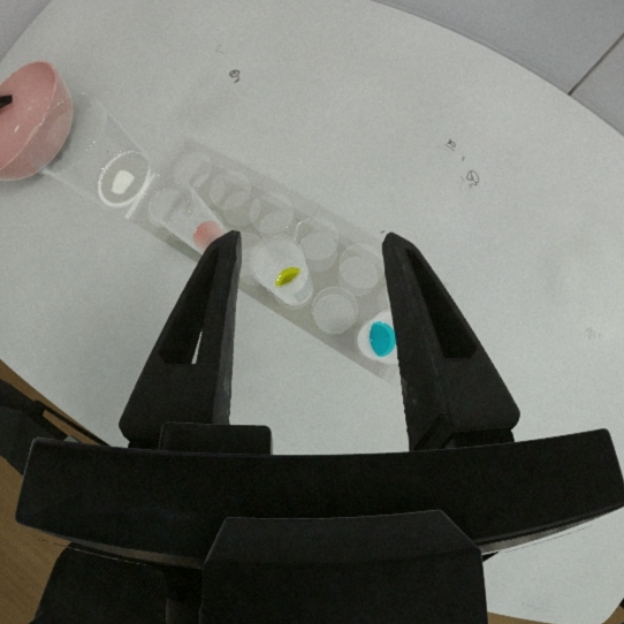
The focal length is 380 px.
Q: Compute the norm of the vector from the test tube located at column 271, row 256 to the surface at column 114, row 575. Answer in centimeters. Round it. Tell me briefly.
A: Looks like 38 cm.
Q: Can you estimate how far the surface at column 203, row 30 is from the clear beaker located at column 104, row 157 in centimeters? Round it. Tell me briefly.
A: Looks like 24 cm.
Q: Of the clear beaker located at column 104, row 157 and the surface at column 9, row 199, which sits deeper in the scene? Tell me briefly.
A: That's the surface at column 9, row 199.
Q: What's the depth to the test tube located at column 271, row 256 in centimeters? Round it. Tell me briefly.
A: It's 24 cm away.
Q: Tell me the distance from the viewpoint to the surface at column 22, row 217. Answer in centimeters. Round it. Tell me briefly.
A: 35 cm or so.
